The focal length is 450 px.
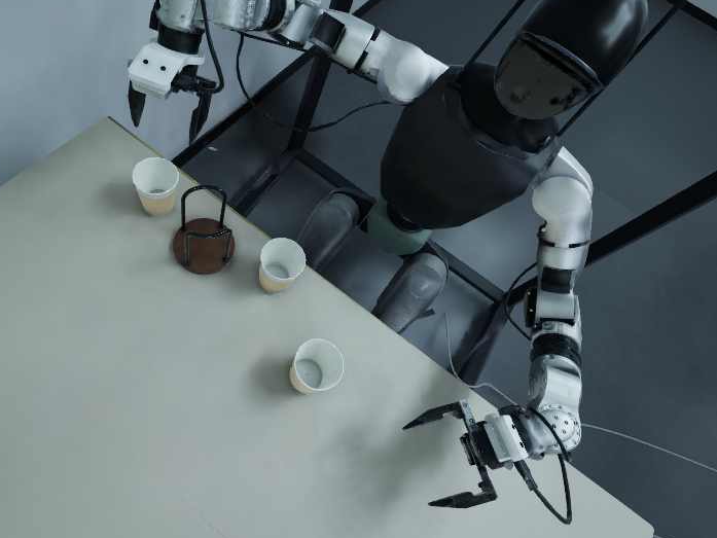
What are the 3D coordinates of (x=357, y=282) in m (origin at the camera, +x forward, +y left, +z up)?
(1.712, 0.014, -0.045)

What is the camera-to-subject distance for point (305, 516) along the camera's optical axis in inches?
25.32

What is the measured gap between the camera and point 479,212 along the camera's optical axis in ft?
2.427

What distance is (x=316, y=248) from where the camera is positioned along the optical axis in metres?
1.008

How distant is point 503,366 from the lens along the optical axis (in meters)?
1.772

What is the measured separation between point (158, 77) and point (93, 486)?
520 millimetres

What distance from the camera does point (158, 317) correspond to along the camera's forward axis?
0.676 meters

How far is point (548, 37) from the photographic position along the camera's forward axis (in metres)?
0.466

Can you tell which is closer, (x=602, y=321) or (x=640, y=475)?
(x=640, y=475)

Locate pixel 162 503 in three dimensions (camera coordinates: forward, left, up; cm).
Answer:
(58.8, 26.1, -30.8)

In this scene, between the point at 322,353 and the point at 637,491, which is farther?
the point at 637,491

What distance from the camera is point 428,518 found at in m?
0.701

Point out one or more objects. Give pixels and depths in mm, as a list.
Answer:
- black wire cup holder [195, 240]: 737 mm

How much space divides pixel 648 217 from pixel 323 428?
3.324ft

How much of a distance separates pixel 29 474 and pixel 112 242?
343mm

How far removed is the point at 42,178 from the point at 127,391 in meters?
0.395

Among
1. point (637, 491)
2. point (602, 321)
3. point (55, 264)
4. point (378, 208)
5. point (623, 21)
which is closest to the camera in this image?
point (623, 21)

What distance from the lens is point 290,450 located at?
67.0 cm
